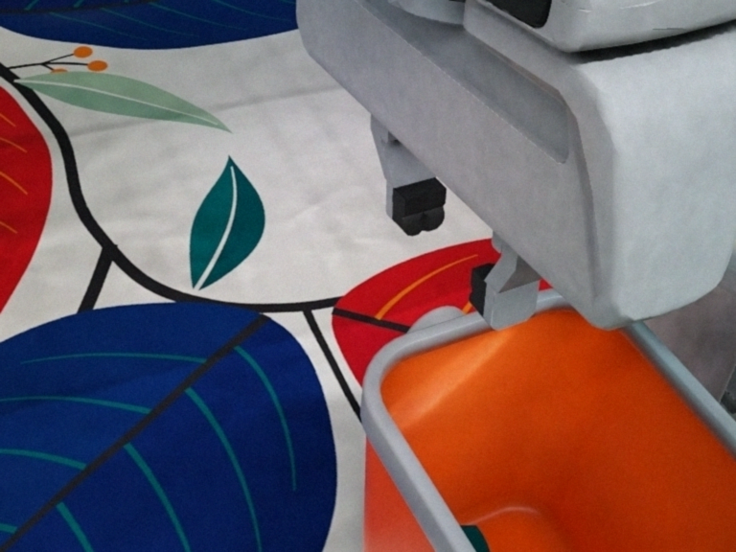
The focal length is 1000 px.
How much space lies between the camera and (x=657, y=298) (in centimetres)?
25.2

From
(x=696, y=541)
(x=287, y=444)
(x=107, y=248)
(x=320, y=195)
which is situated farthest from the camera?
(x=320, y=195)

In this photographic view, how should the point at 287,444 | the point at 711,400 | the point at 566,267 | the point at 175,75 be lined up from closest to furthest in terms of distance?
the point at 566,267 → the point at 711,400 → the point at 287,444 → the point at 175,75

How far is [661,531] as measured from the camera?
43.6 centimetres

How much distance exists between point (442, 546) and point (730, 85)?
0.186 meters

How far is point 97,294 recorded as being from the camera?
61.5 cm

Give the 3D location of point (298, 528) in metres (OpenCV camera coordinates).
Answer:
(-0.035, 0.128, 0.508)

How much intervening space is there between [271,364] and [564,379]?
188 millimetres

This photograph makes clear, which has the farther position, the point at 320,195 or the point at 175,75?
the point at 175,75

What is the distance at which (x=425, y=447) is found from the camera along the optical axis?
0.458 metres

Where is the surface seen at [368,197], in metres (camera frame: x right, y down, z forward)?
(0.000, -0.055, 0.697)

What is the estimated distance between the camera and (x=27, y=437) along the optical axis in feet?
1.732

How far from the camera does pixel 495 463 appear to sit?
1.627ft

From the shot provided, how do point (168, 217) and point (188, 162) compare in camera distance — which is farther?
point (188, 162)

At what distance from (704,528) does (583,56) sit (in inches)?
10.08

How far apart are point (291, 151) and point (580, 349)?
345 mm

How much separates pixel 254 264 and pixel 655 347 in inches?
11.98

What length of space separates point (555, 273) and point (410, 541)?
15.8 centimetres

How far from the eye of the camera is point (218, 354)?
0.583m

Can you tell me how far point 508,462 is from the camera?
501 mm

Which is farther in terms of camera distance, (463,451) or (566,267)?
(463,451)

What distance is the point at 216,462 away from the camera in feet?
1.742

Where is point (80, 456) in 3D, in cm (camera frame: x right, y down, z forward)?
(-15.1, 9.5, 52.5)
